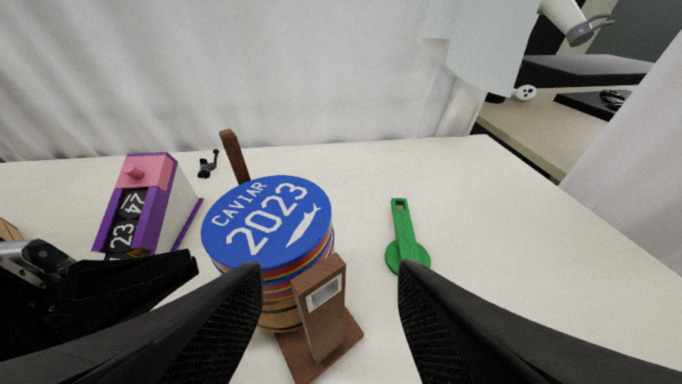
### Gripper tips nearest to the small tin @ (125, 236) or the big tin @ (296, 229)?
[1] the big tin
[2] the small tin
1

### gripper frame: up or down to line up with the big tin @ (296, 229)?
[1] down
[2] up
1

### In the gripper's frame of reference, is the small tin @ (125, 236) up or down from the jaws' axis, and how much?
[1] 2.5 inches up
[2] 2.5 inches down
2

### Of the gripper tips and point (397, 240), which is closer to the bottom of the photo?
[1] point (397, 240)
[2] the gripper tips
2

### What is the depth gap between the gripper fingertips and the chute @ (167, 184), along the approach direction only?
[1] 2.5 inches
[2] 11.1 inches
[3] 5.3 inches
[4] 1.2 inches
2

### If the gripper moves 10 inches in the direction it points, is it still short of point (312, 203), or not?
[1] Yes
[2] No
2

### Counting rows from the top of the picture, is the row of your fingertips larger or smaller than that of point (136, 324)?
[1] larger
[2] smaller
2

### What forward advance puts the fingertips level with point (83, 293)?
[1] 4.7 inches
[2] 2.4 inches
2

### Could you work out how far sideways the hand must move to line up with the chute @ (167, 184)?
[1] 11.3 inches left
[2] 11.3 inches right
1

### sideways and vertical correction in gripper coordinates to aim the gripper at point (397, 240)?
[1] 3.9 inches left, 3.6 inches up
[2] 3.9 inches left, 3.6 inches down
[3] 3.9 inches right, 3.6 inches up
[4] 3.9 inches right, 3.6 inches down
4

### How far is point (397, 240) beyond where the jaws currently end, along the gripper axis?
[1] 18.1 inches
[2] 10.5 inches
2

